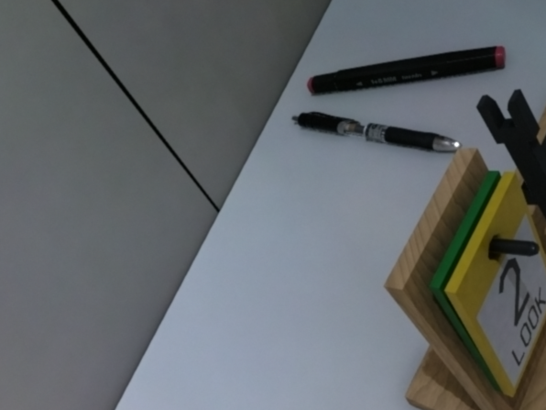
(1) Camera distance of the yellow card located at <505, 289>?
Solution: 20.6 centimetres
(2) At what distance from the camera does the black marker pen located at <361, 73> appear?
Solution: 45.2 centimetres
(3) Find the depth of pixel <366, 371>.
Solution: 29.9 centimetres
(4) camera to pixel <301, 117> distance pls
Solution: 45.5 centimetres
